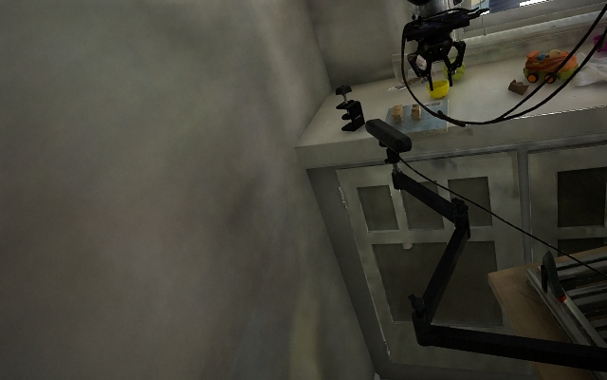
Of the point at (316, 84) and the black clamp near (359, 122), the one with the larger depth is the point at (316, 84).
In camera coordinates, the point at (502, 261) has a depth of 1234 millimetres.
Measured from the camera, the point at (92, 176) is 590 millimetres away.
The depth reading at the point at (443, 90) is 1198 millimetres.
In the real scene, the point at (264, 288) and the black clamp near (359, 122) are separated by 520 millimetres, point to point.
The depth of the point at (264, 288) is 980 millimetres.
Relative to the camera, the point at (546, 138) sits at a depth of 996 millimetres.
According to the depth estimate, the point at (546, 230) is 1135 millimetres from the camera.
